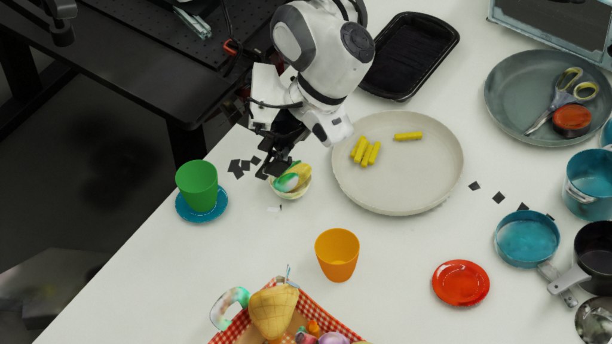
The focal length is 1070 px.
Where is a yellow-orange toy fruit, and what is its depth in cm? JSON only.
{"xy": [278, 304], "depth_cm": 168.7}
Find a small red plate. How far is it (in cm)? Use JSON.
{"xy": [456, 289], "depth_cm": 185.4}
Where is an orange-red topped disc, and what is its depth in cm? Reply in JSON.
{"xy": [575, 125], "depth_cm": 204.1}
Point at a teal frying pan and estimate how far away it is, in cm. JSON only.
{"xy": [525, 235], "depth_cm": 192.0}
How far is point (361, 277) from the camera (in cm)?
188.5
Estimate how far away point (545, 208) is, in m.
1.958
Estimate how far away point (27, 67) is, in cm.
314.0
